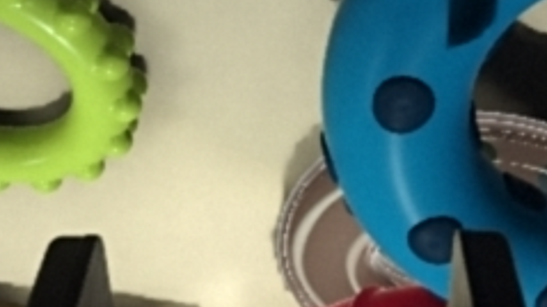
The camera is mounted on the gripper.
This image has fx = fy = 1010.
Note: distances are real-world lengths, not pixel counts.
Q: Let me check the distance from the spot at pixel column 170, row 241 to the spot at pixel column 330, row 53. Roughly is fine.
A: 11cm
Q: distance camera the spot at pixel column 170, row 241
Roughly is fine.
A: 26cm
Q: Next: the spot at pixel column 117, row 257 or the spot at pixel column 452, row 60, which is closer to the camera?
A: The spot at pixel column 452, row 60
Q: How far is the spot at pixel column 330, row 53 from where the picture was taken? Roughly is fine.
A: 16cm
